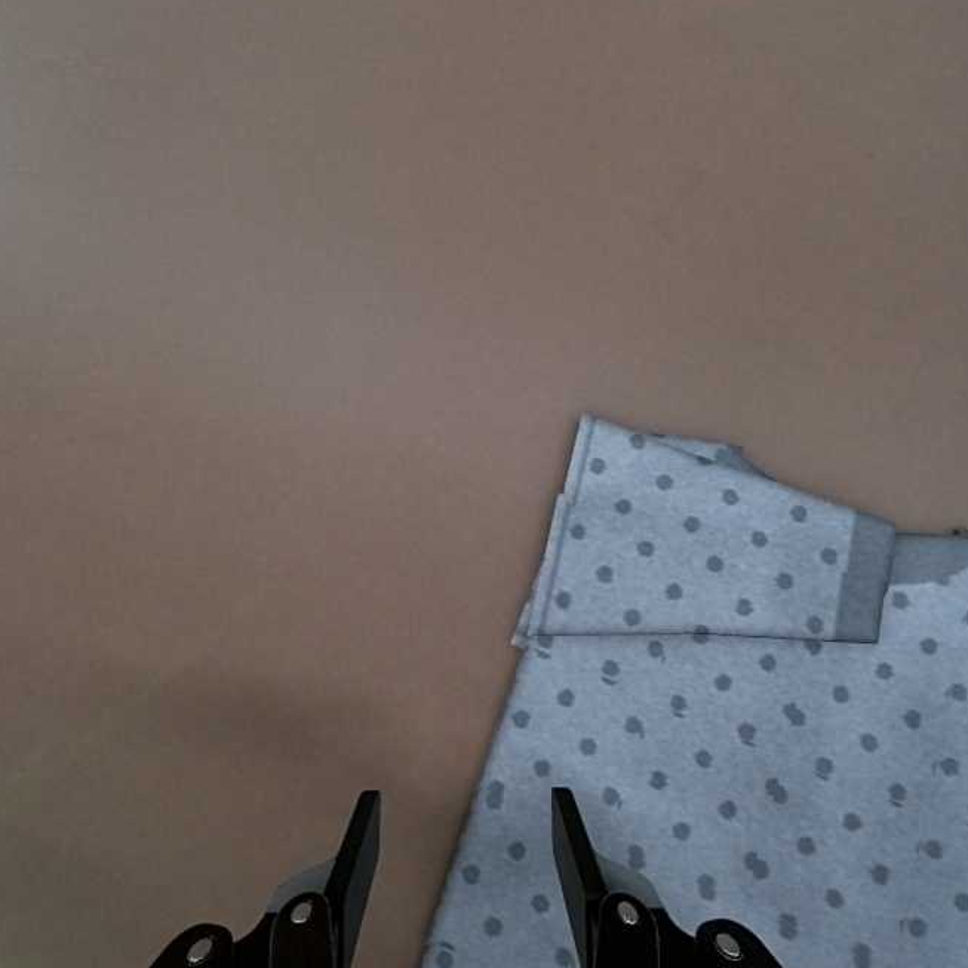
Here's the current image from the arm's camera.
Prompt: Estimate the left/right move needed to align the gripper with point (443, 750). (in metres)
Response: 0.012 metres left

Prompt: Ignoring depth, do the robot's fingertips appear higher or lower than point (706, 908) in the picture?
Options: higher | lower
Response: higher

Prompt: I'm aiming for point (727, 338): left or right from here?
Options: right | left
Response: right

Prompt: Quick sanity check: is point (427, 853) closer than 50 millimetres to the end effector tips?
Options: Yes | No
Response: No

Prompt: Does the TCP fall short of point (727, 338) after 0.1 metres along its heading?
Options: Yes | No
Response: No

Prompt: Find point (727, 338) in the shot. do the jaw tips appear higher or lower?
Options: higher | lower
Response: lower

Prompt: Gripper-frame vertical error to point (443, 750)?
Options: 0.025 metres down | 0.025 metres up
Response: 0.025 metres down

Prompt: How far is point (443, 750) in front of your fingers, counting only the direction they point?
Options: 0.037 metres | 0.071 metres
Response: 0.071 metres

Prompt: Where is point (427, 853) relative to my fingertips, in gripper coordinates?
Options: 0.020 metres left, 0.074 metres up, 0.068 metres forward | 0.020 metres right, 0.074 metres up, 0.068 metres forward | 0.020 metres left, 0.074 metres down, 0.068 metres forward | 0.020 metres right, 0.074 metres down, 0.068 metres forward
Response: 0.020 metres left, 0.074 metres down, 0.068 metres forward

